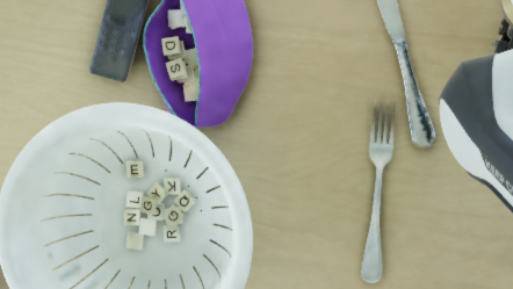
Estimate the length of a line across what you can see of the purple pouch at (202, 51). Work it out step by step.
Actual span ~ 12.3 cm
Endpoints: (142, 45), (252, 56)
Apparent span = sqrt((252 - 142)**2 + (56 - 45)**2) = 111 px
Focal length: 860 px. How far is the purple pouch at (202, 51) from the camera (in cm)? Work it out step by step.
Depth = focal length * actual span / apparent span = 860 * 12.3 / 111 = 95.3 cm
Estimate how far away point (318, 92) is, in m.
0.970
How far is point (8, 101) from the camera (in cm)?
102.2
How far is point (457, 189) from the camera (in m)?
0.962
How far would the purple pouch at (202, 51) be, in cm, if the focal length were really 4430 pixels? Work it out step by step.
Depth = focal length * actual span / apparent span = 4430 * 12.3 / 111 = 490.9 cm
